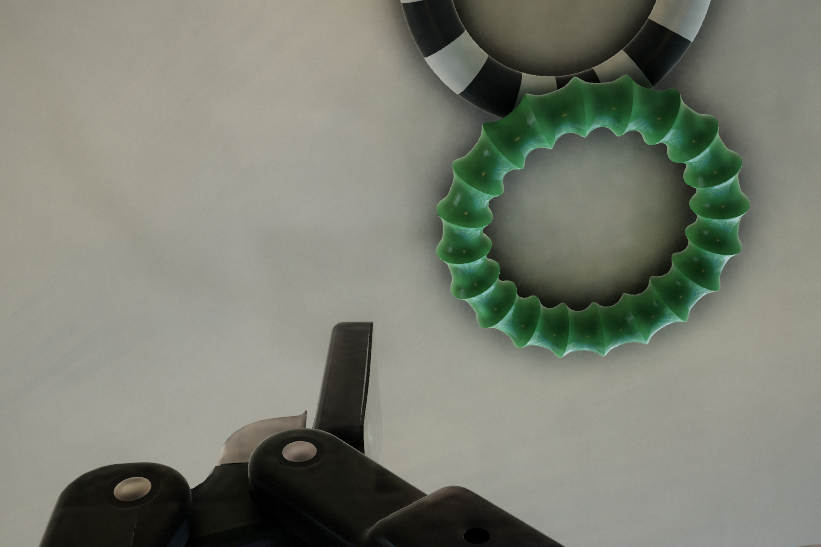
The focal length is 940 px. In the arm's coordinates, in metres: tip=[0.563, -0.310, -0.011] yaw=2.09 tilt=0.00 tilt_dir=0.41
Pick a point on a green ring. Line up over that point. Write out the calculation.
Green ring: pixel (726, 201)
Where the gripper would land: (579, 252)
Error right in the picture ~ 0.026 m
Error up in the picture ~ 0.016 m
Picture right, in the arm's axes = (cos(yaw), sin(yaw)) = (cos(2.09), sin(2.09)) = (-0.496, 0.868)
Picture up, in the arm's axes = (-sin(yaw), cos(yaw)) = (-0.868, -0.496)
Move = error right * picture right + error up * picture up = 0.026 * (-0.496, 0.868) + 0.016 * (-0.868, -0.496) = (-0.027, 0.015) m
Goal = tip + move = (0.563, -0.310) + (-0.027, 0.015) = (0.536, -0.295) m
Length of the move = sqrt((-0.027)**2 + 0.015**2) = 0.031 m
Lined up to begin with (within 0.02 m)? 0.031 >= 0.02, so no
